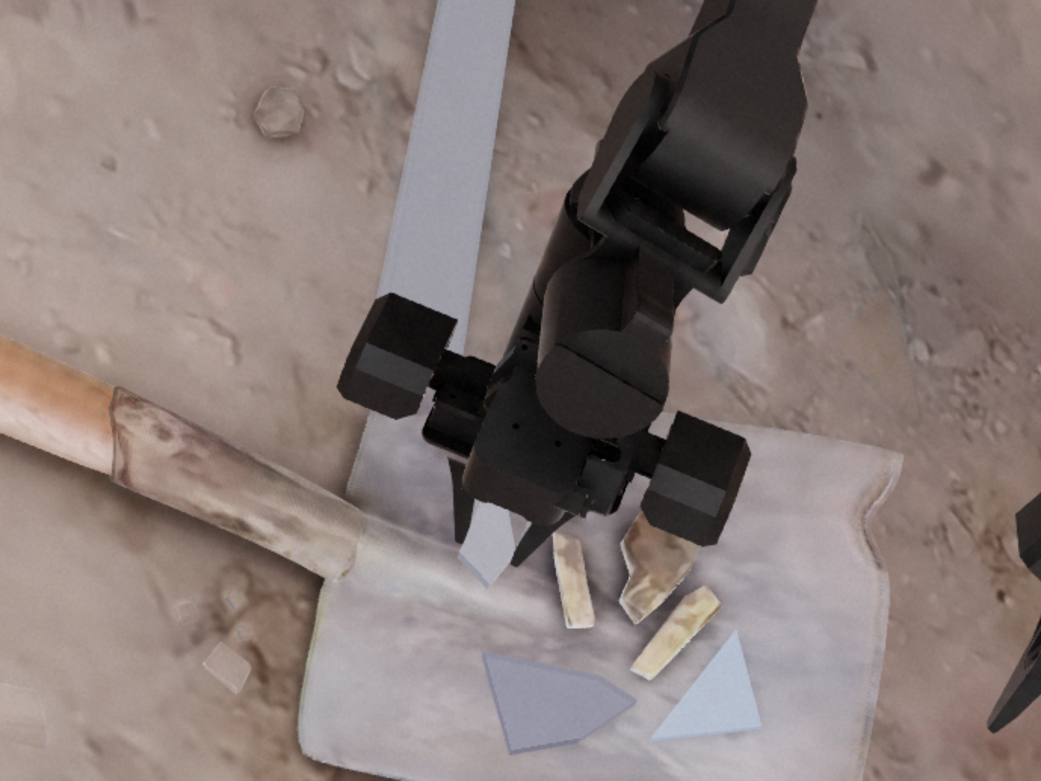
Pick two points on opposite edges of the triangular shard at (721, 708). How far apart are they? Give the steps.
Physical size ~ 3.5 cm
Edge pixels: (692, 685), (750, 731)
Apparent size = sqrt((750 - 692)**2 + (731 - 685)**2) = 74 px
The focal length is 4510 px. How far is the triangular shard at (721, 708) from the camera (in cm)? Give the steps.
Distance = focal length * physical size / apparent size = 4510 * 3.5 / 74 = 213.3 cm
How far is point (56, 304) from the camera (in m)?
2.142
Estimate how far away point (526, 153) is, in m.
2.328
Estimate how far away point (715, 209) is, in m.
1.953
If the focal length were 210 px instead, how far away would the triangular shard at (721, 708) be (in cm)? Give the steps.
Distance = focal length * physical size / apparent size = 210 * 3.5 / 74 = 9.9 cm
